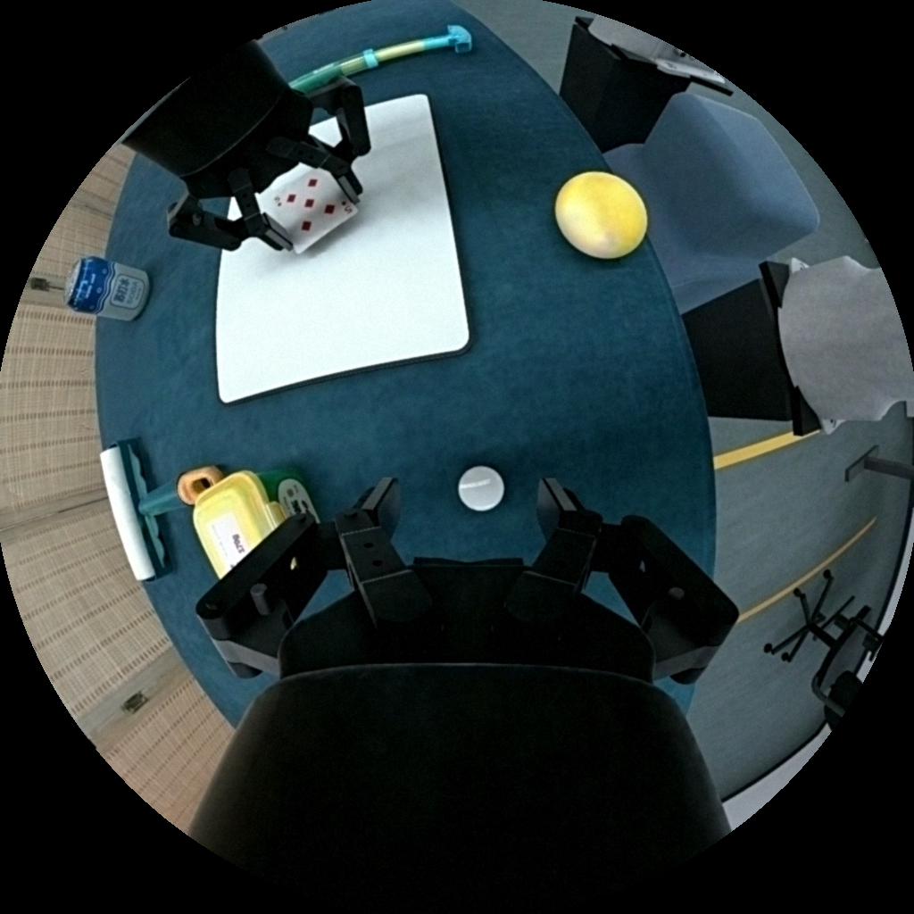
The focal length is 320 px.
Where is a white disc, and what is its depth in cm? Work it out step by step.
Location: (483, 491)
Edges: (458, 488), (503, 488)
Span in the image = 503 − 458 = 45 px
Actual span ≈ 2.9 cm
Depth = focal length × actual span ÷ span in the image = 320 × 2.9 ÷ 45 = 20.6 cm
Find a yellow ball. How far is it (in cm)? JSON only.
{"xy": [594, 211], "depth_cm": 13.7}
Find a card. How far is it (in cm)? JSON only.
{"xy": [306, 195], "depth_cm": 17.8}
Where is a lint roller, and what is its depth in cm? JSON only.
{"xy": [131, 498], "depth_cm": 22.3}
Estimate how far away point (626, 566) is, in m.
0.099
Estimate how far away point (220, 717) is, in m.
0.401
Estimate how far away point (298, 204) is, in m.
0.180
